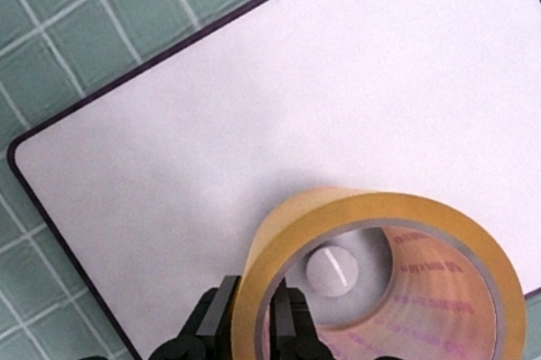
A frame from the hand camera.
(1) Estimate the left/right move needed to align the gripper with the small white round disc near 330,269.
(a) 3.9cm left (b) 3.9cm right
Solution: b
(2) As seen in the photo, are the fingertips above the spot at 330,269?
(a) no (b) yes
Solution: a
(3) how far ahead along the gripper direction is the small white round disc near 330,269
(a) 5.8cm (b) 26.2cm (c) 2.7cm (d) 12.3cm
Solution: c
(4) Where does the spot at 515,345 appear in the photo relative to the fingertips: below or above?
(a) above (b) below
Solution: b
